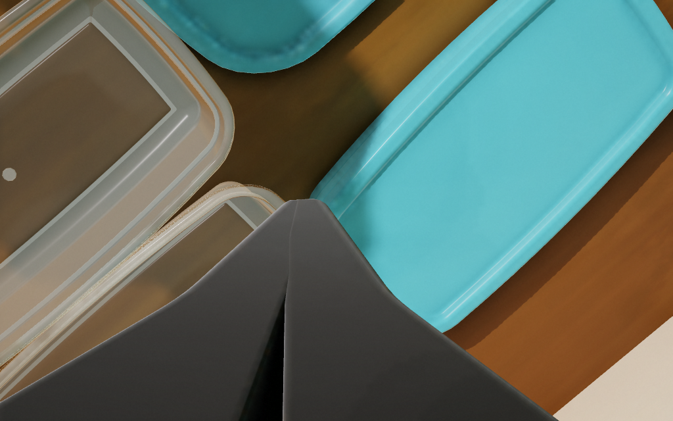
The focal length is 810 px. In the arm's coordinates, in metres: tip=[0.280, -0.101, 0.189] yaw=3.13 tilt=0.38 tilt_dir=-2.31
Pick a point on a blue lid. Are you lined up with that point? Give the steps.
Blue lid: pixel (359, 139)
Spot straight below the gripper: (188, 67)
Offset right in the image: about 0.062 m
Offset up in the image: about -0.033 m
Image right, in the arm's axes = (cos(yaw), sin(yaw)) = (cos(3.13), sin(3.13)) = (-1.000, 0.012)
Image up, in the arm's axes = (-sin(yaw), cos(yaw)) = (-0.012, -1.000)
Move = offset right * image right + offset up * image up = 0.062 * (-1.000, 0.012) + (-0.033) * (-0.012, -1.000) = (-0.062, 0.034) m
Goal = tip + move = (0.280, -0.101) + (-0.062, 0.034) = (0.218, -0.067) m
Length of the move = sqrt((-0.062)^2 + 0.034^2) = 0.071 m
Lined up (within 0.02 m)? 0.071 >= 0.02, so no
